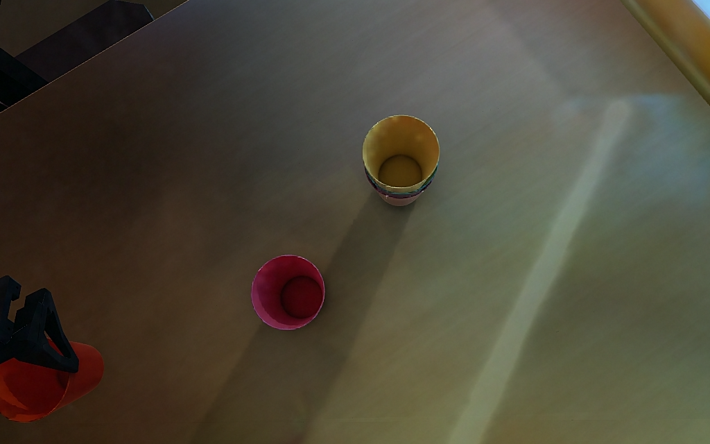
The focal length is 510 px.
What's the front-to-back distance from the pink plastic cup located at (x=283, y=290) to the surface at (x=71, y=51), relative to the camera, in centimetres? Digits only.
62.9
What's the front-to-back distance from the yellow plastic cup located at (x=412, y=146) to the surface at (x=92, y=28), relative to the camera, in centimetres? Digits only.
67.9
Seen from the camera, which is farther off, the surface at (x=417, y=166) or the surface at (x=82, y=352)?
surface at (x=417, y=166)
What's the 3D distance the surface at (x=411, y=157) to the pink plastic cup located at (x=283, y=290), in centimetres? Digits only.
21.5
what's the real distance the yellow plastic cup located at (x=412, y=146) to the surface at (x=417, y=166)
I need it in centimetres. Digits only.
2.9
